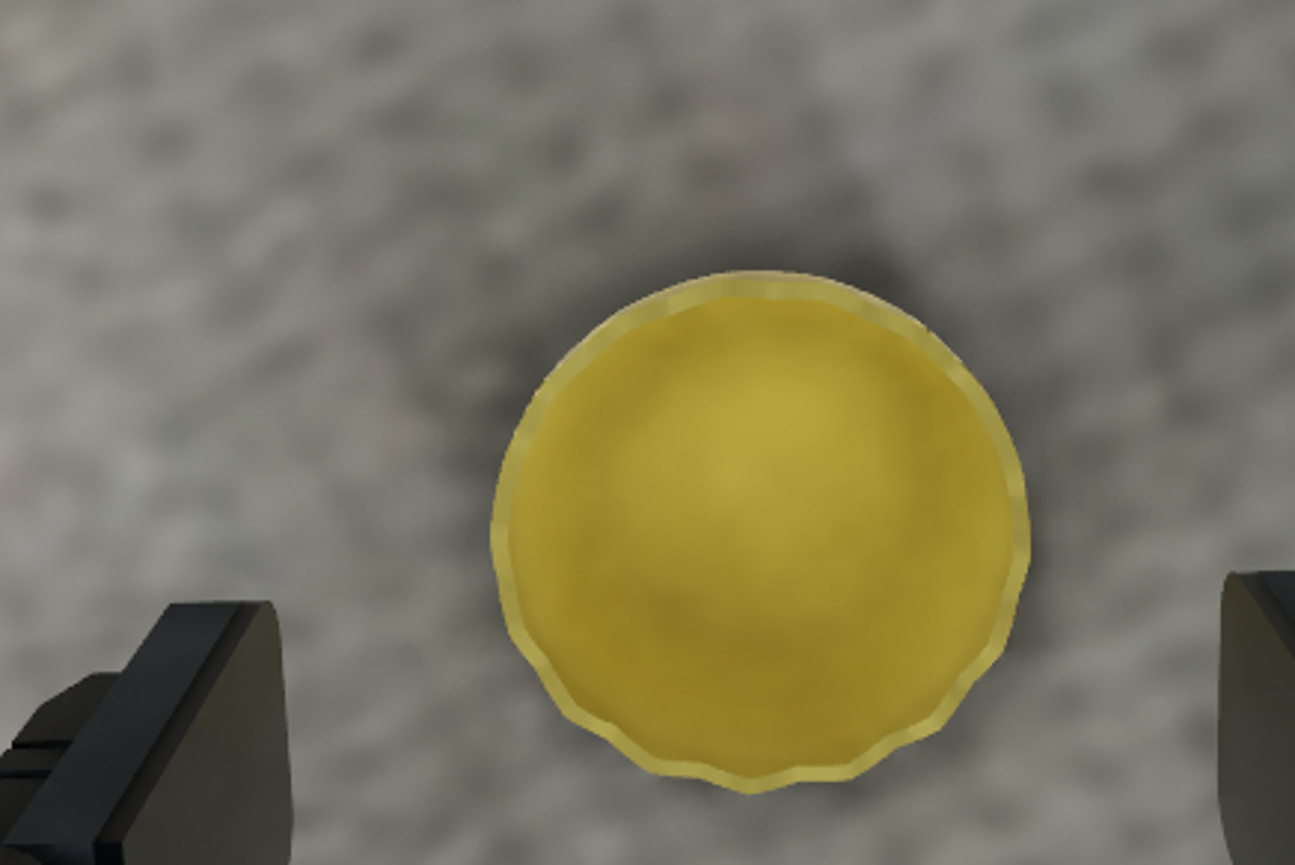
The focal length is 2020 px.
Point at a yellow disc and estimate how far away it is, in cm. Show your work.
Location: (755, 435)
Edges: (502, 466), (1018, 595)
Size in pixels = √((1018 - 502)² + (595 - 466)²) = 532 px
Actual size ≈ 4.7 cm
Distance from the camera = focal length · actual size / size in pixels = 2020 · 4.7 / 532 = 17.8 cm
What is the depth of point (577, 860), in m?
0.205
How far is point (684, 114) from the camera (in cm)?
19.0
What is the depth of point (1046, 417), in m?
0.197
